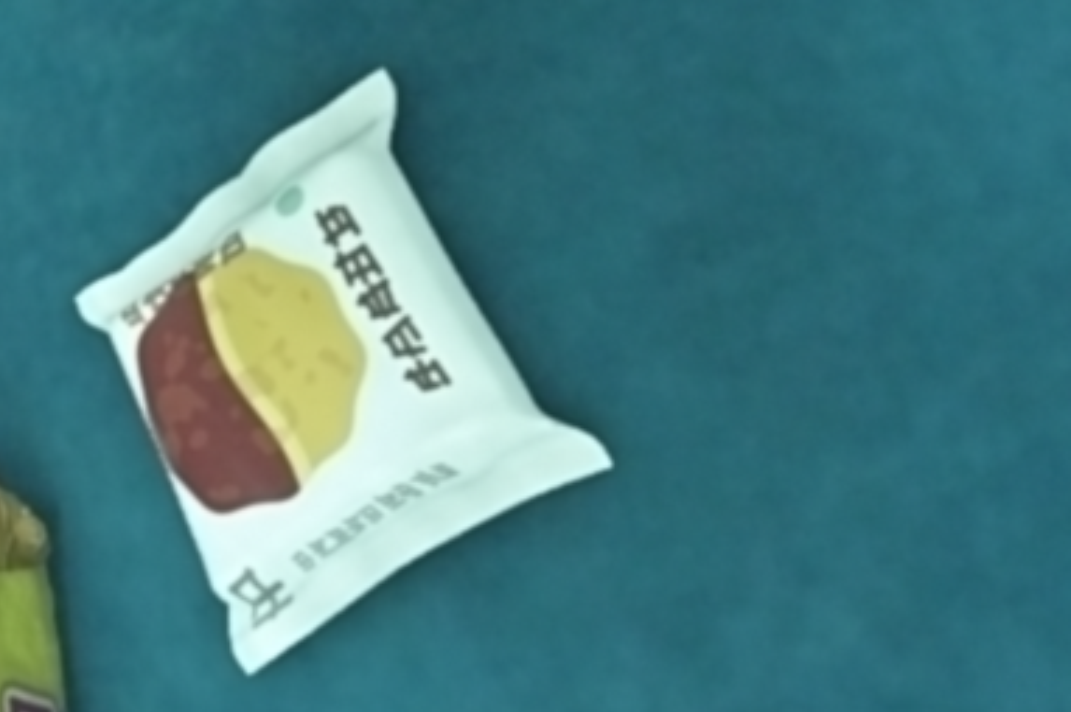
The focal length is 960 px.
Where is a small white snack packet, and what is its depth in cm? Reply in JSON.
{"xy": [298, 278], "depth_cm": 18.9}
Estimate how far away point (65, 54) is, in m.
0.245
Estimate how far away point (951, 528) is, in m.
0.170
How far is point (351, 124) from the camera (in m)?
0.207
